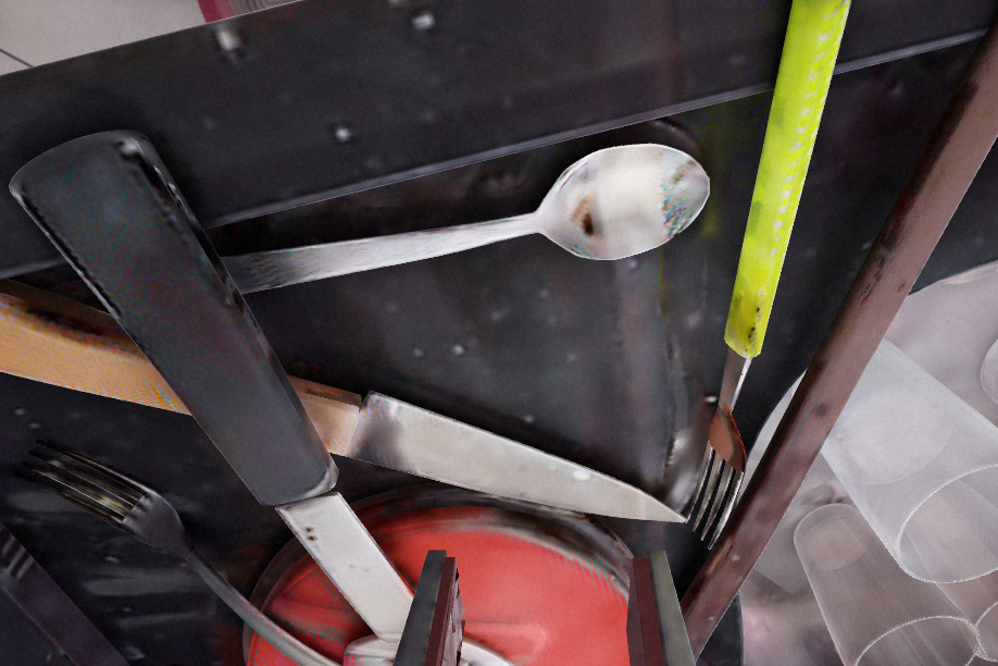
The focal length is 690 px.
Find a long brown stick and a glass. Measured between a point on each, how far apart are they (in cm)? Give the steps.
Long brown stick: pixel (810, 422), depth ≈ 22.7 cm
Glass: pixel (863, 590), depth ≈ 37.9 cm
Offset across the image ≈ 12.7 cm
Depth offset = 37.9 − 22.7 = 15.2 cm
Straight-line distance = √(offset across the image² + depth offset²) = √(12.7² + 15.2²) = 19.8 cm
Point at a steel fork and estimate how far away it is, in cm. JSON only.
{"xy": [153, 526], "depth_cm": 24.1}
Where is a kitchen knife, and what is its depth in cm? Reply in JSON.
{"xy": [574, 486], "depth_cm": 24.7}
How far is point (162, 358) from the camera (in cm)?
17.3
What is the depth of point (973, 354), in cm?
39.5
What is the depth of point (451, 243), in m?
0.194
